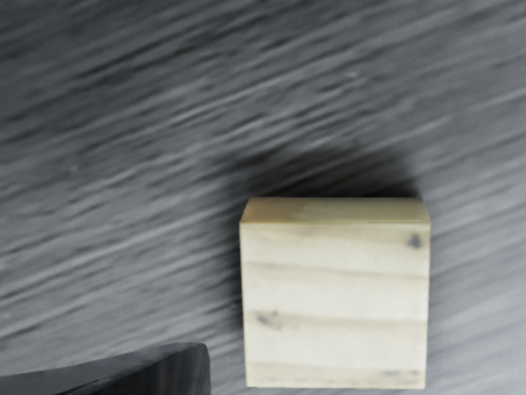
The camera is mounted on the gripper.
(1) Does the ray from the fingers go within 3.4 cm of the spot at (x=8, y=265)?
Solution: no
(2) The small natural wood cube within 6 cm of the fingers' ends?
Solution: yes
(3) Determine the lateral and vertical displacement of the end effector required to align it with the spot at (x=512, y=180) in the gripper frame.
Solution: right: 2.0 cm, up: 1.7 cm
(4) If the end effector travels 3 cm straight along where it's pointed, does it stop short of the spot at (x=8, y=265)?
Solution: yes
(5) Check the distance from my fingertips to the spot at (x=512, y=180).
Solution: approximately 4.9 cm
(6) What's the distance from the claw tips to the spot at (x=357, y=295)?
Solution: approximately 2.7 cm
